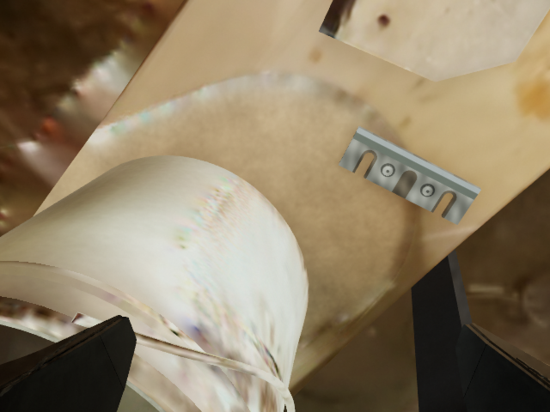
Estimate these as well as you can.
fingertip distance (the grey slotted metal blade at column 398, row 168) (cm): 22
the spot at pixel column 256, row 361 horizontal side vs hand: left
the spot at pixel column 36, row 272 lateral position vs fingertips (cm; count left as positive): +10
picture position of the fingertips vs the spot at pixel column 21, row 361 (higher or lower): higher
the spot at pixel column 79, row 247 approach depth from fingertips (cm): 8
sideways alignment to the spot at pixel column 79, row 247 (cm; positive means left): +10
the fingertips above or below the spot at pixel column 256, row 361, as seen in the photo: above
